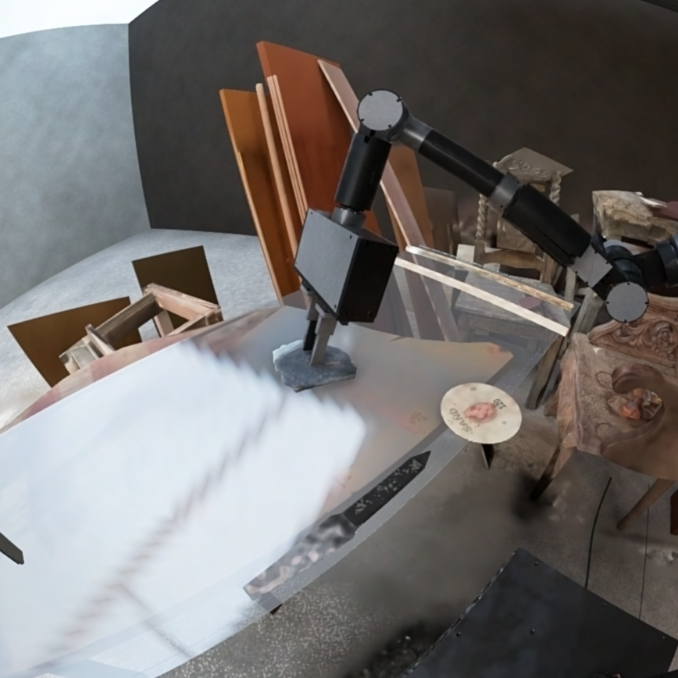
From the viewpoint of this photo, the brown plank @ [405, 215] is 97 centimeters away.
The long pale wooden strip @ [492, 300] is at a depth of 55 centimeters.
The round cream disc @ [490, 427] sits 33 centimeters from the camera.
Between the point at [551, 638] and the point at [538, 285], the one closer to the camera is the point at [551, 638].
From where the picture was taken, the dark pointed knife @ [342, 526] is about 25 centimeters away.
